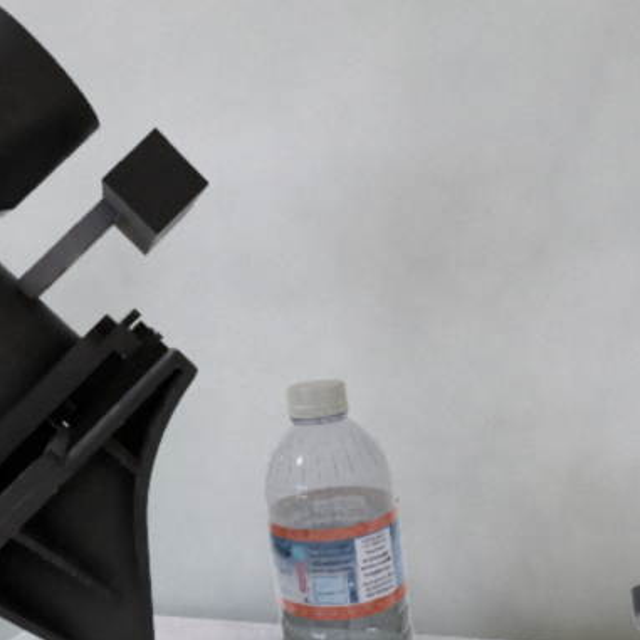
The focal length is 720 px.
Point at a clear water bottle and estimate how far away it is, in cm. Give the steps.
Pixel: (333, 577)
Endpoints: (278, 621), (409, 604)
Size in pixels = √((409 - 278)² + (621 - 604)²) = 132 px
Actual size ≈ 6.2 cm
Depth = focal length × actual size / size in pixels = 720 × 6.2 / 132 = 33.8 cm
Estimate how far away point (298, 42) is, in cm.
47.1
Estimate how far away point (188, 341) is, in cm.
53.0
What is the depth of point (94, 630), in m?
0.251
